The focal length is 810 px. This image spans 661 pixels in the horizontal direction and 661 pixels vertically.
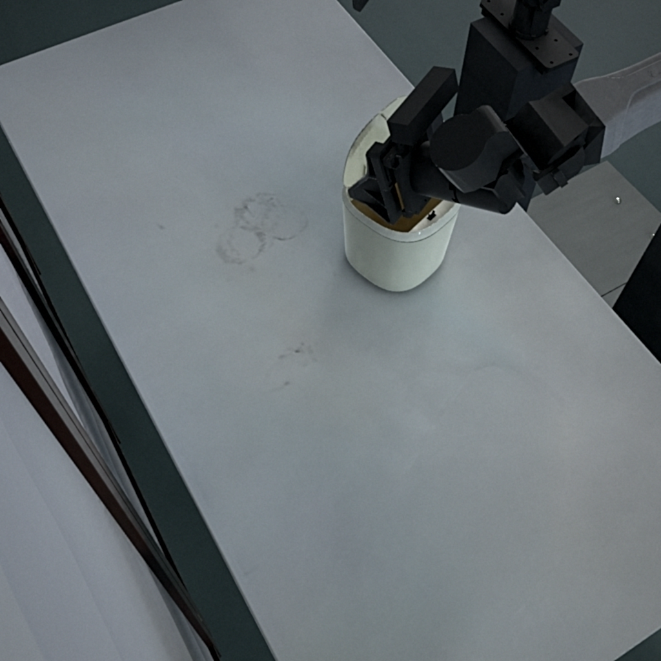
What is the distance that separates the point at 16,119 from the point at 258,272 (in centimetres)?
49.6

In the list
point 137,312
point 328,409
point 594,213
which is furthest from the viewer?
point 594,213

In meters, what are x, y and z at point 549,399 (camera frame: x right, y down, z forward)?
(0.283, 0.089, 1.050)

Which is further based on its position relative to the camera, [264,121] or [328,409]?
[264,121]

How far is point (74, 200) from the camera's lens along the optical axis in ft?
3.976

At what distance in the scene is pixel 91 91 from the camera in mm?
1328

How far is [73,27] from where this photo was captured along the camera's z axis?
247.4 centimetres

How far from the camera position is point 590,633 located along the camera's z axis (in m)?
0.904

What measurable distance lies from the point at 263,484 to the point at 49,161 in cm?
62.6

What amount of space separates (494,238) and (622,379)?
0.893 feet

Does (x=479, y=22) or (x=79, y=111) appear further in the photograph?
(x=479, y=22)

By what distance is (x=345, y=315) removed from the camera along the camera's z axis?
111.3 cm

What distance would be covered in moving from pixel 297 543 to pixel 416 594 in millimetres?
148

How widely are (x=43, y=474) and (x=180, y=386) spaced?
0.586m

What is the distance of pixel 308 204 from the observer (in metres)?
1.211

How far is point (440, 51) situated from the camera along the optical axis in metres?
2.430

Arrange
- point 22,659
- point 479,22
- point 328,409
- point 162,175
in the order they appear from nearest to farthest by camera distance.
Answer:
point 22,659
point 328,409
point 162,175
point 479,22

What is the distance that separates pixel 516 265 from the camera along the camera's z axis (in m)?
1.157

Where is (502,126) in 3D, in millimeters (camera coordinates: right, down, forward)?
(157, -186, 741)

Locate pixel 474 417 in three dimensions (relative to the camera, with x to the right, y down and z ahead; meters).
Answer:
(0.183, 0.112, 1.036)

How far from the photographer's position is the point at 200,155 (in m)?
1.259

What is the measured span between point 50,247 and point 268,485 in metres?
1.301

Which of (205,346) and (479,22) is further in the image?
(479,22)
